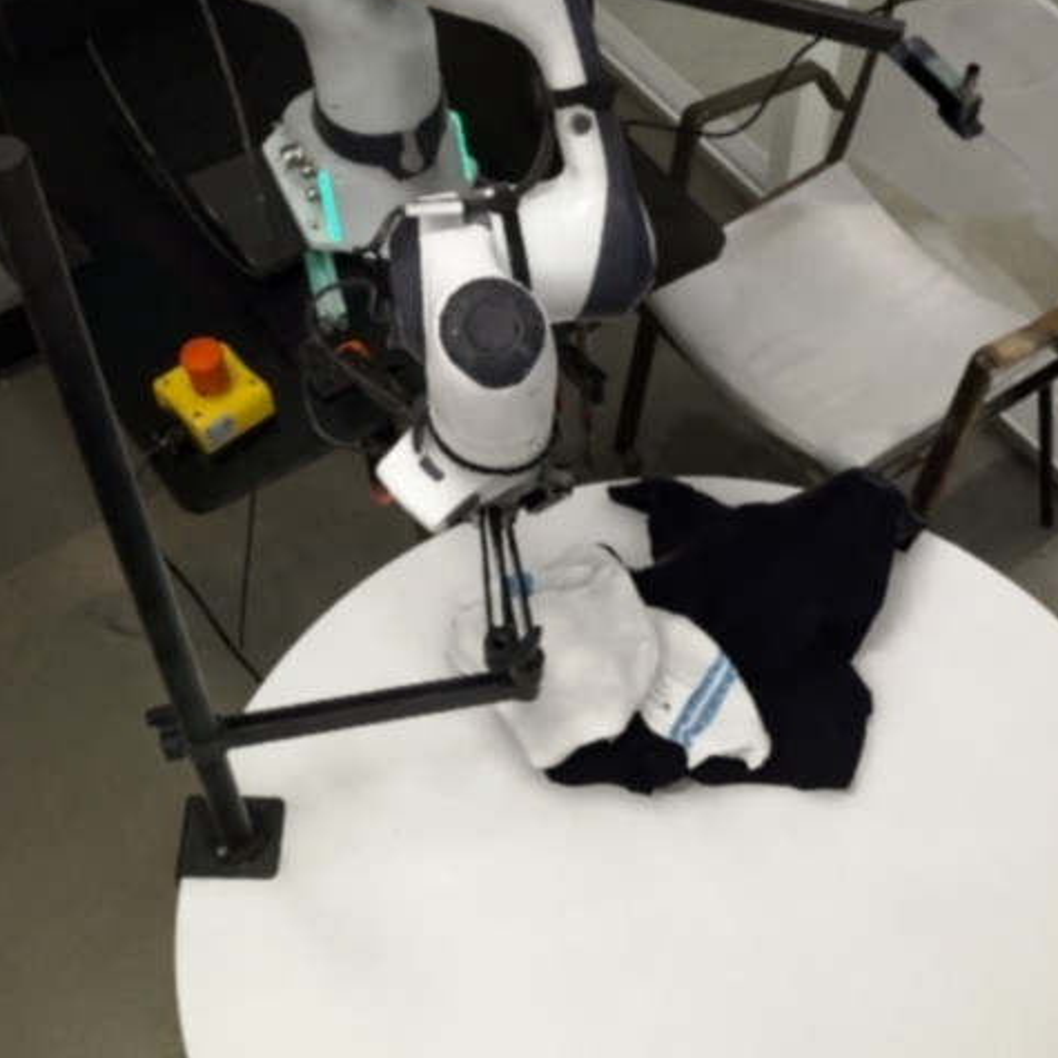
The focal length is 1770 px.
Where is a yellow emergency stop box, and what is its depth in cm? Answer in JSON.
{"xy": [217, 422], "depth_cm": 154.1}
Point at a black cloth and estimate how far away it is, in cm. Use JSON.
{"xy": [780, 566], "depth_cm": 163.7}
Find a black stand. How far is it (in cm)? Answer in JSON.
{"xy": [16, 183], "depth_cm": 89.3}
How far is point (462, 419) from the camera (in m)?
1.16
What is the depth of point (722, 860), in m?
1.55
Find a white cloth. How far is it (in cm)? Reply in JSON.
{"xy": [627, 669], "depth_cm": 157.3}
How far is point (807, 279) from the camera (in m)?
2.36
